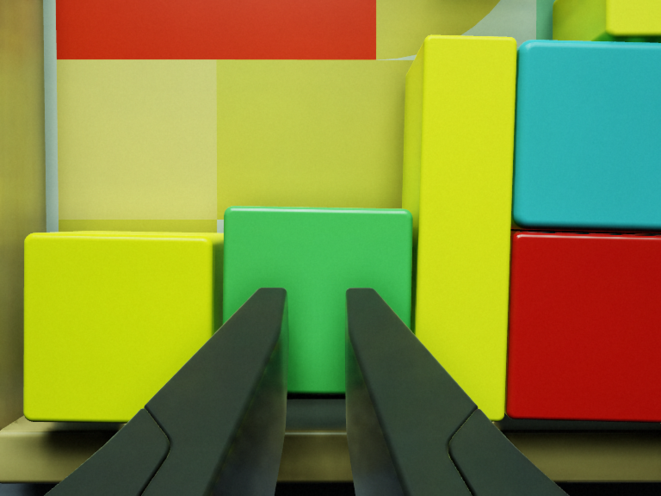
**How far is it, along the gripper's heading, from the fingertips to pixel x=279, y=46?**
0.051 m.

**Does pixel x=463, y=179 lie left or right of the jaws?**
Right.

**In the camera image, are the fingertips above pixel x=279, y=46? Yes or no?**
No.

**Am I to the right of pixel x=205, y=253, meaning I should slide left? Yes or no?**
Yes.

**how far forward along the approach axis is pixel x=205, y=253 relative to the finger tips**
0.007 m.

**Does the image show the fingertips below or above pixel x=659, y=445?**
Above.

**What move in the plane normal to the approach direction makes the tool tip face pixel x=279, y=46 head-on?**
Left 0.008 m; up 0.026 m.

